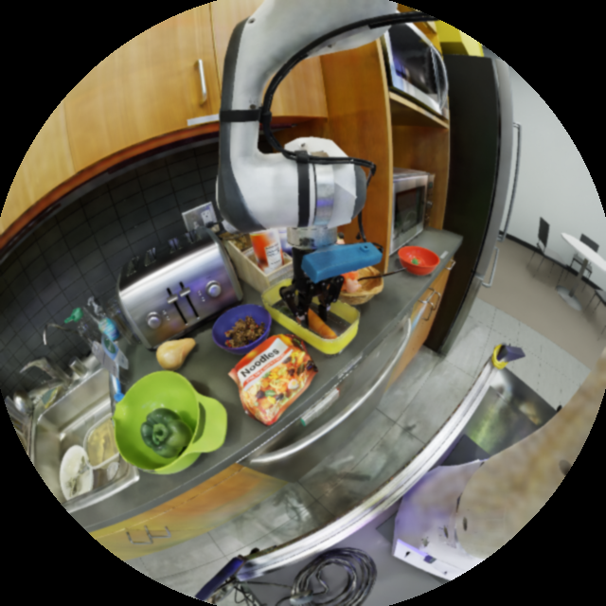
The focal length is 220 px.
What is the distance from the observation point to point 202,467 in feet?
0.877

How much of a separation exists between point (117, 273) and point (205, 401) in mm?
564

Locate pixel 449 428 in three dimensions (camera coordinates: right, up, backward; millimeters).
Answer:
(219, -188, -235)

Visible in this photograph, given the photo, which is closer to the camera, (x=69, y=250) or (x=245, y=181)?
(x=245, y=181)

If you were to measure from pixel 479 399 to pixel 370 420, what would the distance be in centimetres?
94.9

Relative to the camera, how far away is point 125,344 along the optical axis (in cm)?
52.0

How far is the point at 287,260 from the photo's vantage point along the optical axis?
61.3 centimetres

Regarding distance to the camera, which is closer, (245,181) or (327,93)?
(245,181)

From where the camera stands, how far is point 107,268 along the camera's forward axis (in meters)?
0.484

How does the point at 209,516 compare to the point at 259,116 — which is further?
the point at 209,516

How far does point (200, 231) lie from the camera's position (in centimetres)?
53.3

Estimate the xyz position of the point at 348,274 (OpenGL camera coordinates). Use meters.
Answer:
(0.111, 0.070, -0.514)

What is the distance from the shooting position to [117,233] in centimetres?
46.9

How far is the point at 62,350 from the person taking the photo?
418mm

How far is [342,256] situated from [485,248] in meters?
0.958

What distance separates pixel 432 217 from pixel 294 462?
118.5 centimetres

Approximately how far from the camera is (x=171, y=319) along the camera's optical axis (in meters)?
0.452
